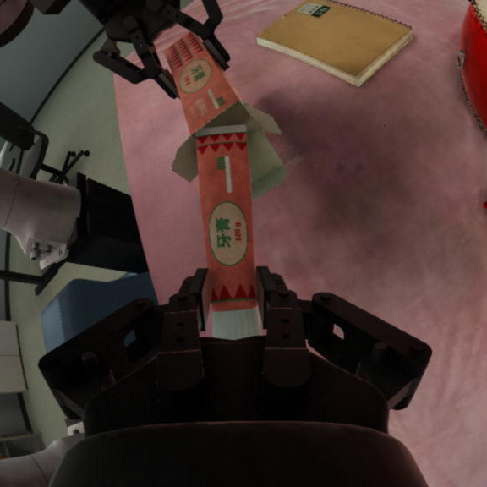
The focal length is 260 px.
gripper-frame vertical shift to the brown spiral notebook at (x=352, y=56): 22.6 centimeters up
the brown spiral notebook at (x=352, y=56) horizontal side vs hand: right
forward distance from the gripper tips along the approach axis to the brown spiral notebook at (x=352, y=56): 15.4 centimeters
